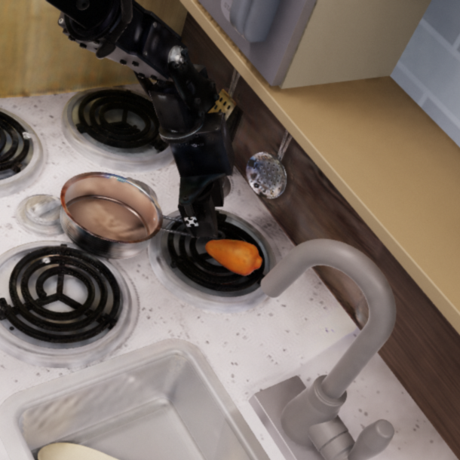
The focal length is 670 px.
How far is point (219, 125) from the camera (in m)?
0.55
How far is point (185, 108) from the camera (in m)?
0.54
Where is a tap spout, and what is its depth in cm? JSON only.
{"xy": [335, 251], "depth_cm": 45.8}
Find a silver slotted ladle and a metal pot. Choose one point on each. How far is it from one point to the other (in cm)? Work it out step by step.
Silver slotted ladle: at (250, 170), depth ≈ 73.3 cm
Metal pot: at (114, 223), depth ≈ 66.5 cm
Offset in the image plane ≈ 14.9 cm
Depth offset = 73.3 - 66.5 = 6.8 cm
Total distance = √(offset in the image plane² + depth offset²) = √(14.9² + 6.8²) = 16.4 cm
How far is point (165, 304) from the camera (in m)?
0.64
